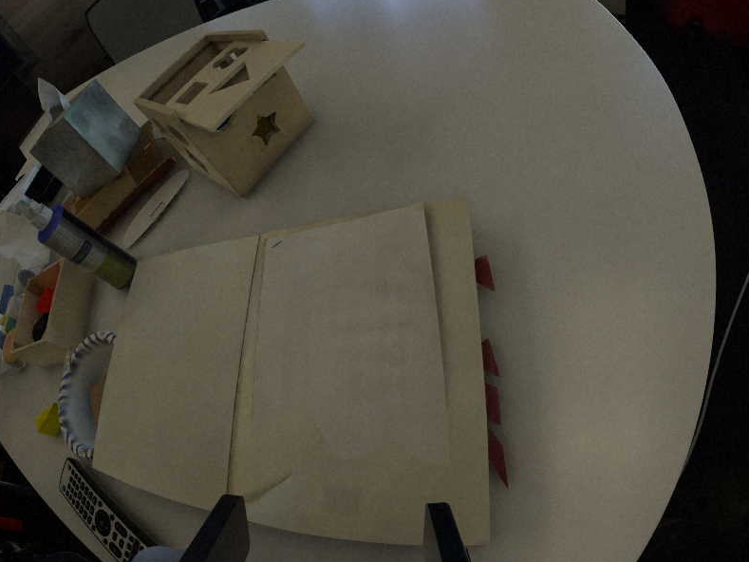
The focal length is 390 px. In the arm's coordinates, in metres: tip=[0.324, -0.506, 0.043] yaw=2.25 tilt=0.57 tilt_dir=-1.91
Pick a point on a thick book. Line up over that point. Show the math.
Thick book: pixel (196, 318)
Going straight down, the gripper lands at: (417, 492)
Gap right in the image ≈ -0.194 m
Gap up in the image ≈ 0.132 m
Image right, in the arm's axes = (cos(yaw), sin(yaw)) = (cos(2.25), sin(2.25)) = (-0.628, 0.778)
Image up, in the arm's axes = (-sin(yaw), cos(yaw)) = (-0.778, -0.628)
Move = gap right × image right + gap up × image up = -0.194 × (-0.628, 0.778) + 0.132 × (-0.778, -0.628) = (0.019, -0.234) m
Goal = tip + move = (0.324, -0.506) + (0.019, -0.234) = (0.343, -0.740) m
Distance to move = √(0.019² + (-0.234)²) = 0.235 m
Already lined up (within 0.02 m)? 0.235 ≥ 0.02, so no
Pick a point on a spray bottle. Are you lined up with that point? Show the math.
Spray bottle: pixel (101, 253)
Going straight down, the gripper lands at: (417, 492)
Gap right in the image ≈ -0.365 m
Gap up in the image ≈ 0.218 m
Image right, in the arm's axes = (cos(yaw), sin(yaw)) = (cos(2.25), sin(2.25)) = (-0.628, 0.778)
Image up, in the arm's axes = (-sin(yaw), cos(yaw)) = (-0.778, -0.628)
Move = gap right × image right + gap up × image up = -0.365 × (-0.628, 0.778) + 0.218 × (-0.778, -0.628) = (0.060, -0.421) m
Goal = tip + move = (0.324, -0.506) + (0.060, -0.421) = (0.384, -0.927) m
Distance to move = √(0.060² + (-0.421)²) = 0.425 m
Lined up (within 0.02 m)? 0.425 ≥ 0.02, so no
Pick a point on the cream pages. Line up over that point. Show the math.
Cream pages: pixel (331, 352)
Going straight down, the gripper lands at: (417, 492)
Gap right in the image ≈ -0.058 m
Gap up in the image ≈ 0.094 m
Image right, in the arm's axes = (cos(yaw), sin(yaw)) = (cos(2.25), sin(2.25)) = (-0.628, 0.778)
Image up, in the arm's axes = (-sin(yaw), cos(yaw)) = (-0.778, -0.628)
Move = gap right × image right + gap up × image up = -0.058 × (-0.628, 0.778) + 0.094 × (-0.778, -0.628) = (-0.037, -0.104) m
Goal = tip + move = (0.324, -0.506) + (-0.037, -0.104) = (0.287, -0.610) m
Distance to move = √((-0.037)² + (-0.104)²) = 0.110 m
Already lined up (within 0.02 m)? 0.110 ≥ 0.02, so no
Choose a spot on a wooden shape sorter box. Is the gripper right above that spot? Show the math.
Wooden shape sorter box: pixel (215, 86)
Going straight down, the gripper lands at: (417, 492)
Gap right in the image ≈ -0.165 m
Gap up in the image ≈ 0.338 m
Image right, in the arm's axes = (cos(yaw), sin(yaw)) = (cos(2.25), sin(2.25)) = (-0.628, 0.778)
Image up, in the arm's axes = (-sin(yaw), cos(yaw)) = (-0.778, -0.628)
Move = gap right × image right + gap up × image up = -0.165 × (-0.628, 0.778) + 0.338 × (-0.778, -0.628) = (-0.159, -0.341) m
Goal = tip + move = (0.324, -0.506) + (-0.159, -0.341) = (0.165, -0.847) m
Distance to move = √((-0.159)² + (-0.341)²) = 0.376 m
Lined up (within 0.02 m)? 0.376 ≥ 0.02, so no
